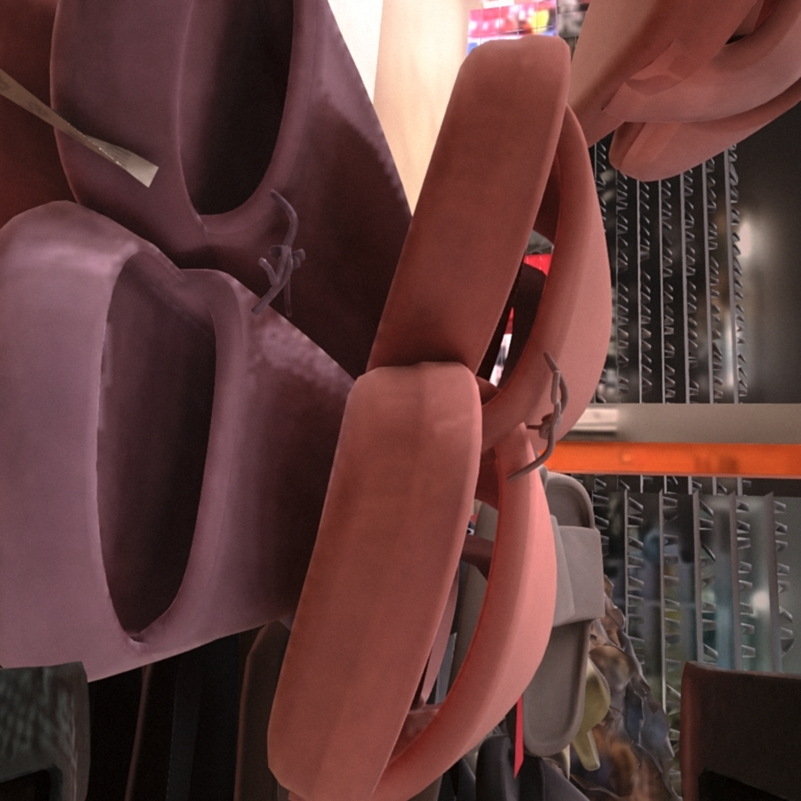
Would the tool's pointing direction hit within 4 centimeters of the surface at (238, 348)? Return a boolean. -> False
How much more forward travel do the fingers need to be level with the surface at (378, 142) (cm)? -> About 17.4 centimeters.
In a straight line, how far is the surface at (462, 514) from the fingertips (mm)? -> About 52 millimeters.
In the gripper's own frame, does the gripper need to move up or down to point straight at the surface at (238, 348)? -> Up.
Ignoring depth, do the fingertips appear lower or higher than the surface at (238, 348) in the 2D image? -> Lower.
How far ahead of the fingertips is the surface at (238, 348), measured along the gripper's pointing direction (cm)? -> About 9.4 centimeters.
